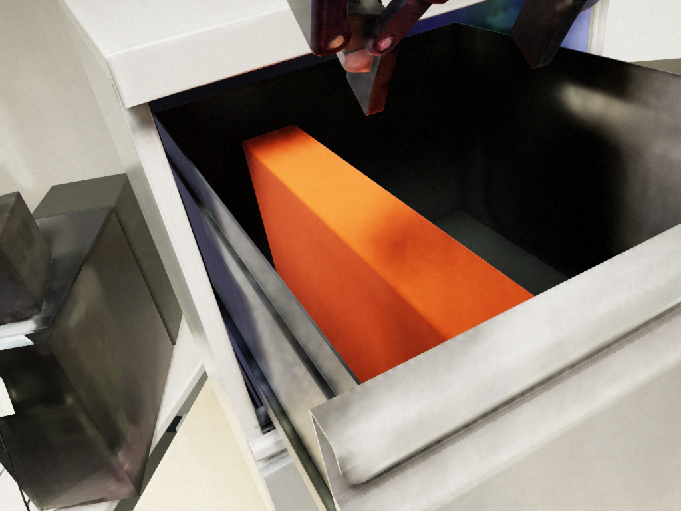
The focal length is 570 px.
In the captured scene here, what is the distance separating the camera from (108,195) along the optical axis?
4.033ft

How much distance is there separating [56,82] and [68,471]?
859 millimetres

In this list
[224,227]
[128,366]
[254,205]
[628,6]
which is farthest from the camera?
[128,366]

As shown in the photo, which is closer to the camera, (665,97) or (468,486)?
(468,486)

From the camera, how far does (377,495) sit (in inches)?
5.60

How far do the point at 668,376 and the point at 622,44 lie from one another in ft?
2.365

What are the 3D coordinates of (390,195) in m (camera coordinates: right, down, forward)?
(0.030, -0.035, 0.338)

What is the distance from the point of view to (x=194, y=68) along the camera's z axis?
32.0 centimetres

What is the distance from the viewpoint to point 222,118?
1.714ft

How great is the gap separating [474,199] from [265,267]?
1.460 ft

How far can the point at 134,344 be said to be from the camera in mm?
1166

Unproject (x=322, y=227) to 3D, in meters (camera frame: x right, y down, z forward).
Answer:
(-0.011, -0.017, 0.336)

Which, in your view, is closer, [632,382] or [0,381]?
[632,382]

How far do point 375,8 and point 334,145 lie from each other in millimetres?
406

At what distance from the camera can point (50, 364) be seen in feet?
2.855

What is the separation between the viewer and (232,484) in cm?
86.7

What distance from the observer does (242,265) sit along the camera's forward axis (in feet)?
1.122

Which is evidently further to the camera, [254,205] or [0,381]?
[0,381]

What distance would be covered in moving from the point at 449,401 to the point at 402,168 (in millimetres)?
534

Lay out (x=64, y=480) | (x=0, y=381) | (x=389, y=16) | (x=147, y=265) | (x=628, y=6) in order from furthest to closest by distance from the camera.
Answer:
(x=147, y=265)
(x=64, y=480)
(x=0, y=381)
(x=628, y=6)
(x=389, y=16)

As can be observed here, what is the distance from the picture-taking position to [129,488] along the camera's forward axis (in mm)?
1054

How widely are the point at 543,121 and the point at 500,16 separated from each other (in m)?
0.114

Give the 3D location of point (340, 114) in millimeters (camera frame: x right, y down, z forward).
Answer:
(0, -142, 576)
